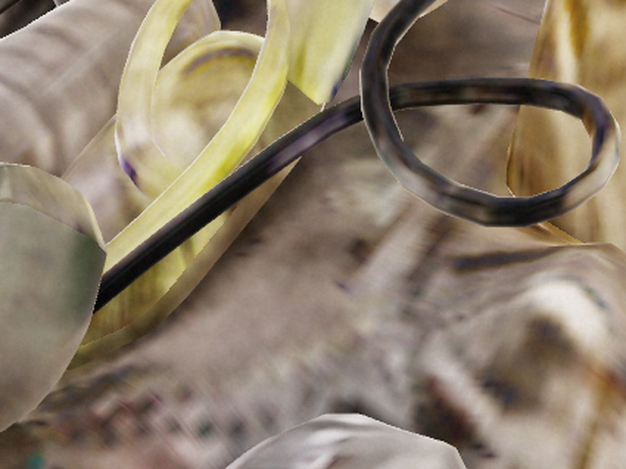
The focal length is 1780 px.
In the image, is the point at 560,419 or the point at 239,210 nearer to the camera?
the point at 560,419

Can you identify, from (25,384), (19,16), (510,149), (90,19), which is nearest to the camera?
(25,384)

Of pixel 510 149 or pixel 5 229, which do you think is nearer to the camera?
pixel 5 229

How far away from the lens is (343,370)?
0.268m

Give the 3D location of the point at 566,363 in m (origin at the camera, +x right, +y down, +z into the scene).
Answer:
(0.036, 0.018, 0.252)

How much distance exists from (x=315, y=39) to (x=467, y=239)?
4.0cm

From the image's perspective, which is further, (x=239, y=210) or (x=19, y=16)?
(x=19, y=16)

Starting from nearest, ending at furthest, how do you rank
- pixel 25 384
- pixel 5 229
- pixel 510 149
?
1. pixel 5 229
2. pixel 25 384
3. pixel 510 149

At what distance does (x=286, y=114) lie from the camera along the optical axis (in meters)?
0.291

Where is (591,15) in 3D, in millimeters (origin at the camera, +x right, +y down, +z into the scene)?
(44, -35, 283)

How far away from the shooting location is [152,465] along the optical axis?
9.91 inches

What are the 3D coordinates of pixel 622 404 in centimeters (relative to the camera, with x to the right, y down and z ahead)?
(4.3, 2.4, 24.8)

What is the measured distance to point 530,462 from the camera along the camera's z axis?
24.9cm

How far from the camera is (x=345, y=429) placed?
245mm

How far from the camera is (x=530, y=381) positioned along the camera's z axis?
25.4cm

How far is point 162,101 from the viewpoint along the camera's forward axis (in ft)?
0.952

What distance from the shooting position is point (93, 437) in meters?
0.253

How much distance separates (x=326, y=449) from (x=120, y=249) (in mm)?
46

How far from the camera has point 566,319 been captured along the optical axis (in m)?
0.255

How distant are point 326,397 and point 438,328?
20 millimetres

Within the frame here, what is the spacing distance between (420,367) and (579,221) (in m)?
0.037

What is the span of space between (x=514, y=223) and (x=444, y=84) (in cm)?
3.3
